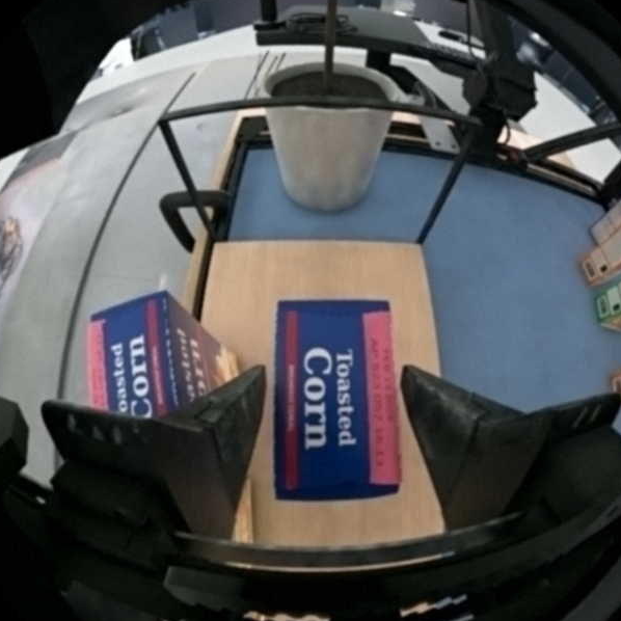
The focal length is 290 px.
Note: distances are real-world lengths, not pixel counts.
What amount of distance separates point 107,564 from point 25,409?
174.8cm

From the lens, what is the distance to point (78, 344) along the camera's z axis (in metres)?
1.052

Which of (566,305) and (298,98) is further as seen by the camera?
(566,305)

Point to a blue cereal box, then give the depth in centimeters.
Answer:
[314, 419], 9.2 centimeters

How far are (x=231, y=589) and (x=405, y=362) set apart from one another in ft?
0.701

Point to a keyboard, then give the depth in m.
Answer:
(438, 52), 0.515 m

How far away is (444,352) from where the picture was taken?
266mm

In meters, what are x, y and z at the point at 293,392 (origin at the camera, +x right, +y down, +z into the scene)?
(-0.006, 0.028, 0.096)

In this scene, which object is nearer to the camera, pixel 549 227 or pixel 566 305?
pixel 566 305

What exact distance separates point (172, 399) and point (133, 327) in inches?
1.39

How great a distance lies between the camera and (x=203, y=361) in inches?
5.46

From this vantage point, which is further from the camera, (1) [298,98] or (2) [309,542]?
(2) [309,542]

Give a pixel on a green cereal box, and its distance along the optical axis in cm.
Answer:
(610, 307), 25.2 cm

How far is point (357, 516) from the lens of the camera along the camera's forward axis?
174mm

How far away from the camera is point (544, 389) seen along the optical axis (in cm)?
24.5

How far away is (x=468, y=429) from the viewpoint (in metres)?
0.062

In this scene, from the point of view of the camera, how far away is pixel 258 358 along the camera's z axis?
22.1cm

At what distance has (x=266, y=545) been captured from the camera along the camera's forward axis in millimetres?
39

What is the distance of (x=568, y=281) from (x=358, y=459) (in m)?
0.421

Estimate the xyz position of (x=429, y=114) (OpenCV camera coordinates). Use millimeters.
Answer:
(69, -117, 136)
